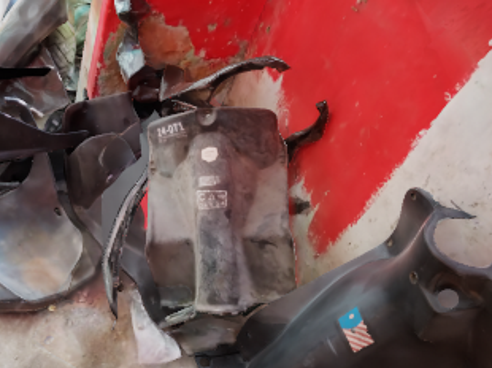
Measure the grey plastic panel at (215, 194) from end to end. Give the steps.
Actual size ≈ 42.3 cm
Endpoints: (208, 108), (225, 315)
Apparent size = √((225 − 208)² + (315 − 108)²) = 208 px
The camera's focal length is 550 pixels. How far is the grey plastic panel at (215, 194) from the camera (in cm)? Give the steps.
Distance from the camera = focal length × actual size ÷ apparent size = 550 × 42.3 ÷ 208 = 111.9 cm
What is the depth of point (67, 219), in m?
1.30
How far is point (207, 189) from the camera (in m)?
1.11
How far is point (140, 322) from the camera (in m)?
1.20
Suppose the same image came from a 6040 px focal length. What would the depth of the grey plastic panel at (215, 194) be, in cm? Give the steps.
Distance from the camera = focal length × actual size ÷ apparent size = 6040 × 42.3 ÷ 208 = 1228.3 cm
